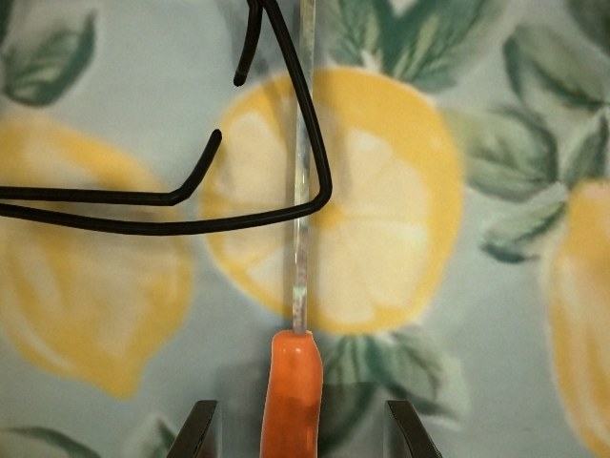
- sensor-to-pixel (111, 118) distance: 4.3 inches
- depth at pixel (306, 357): 4.1 inches
- distance camera to the orange handled utensil seen at (291, 357): 4.0 inches
- estimated 3D distance, the orange handled utensil seen at (291, 357) to pixel (187, 132): 2.7 inches
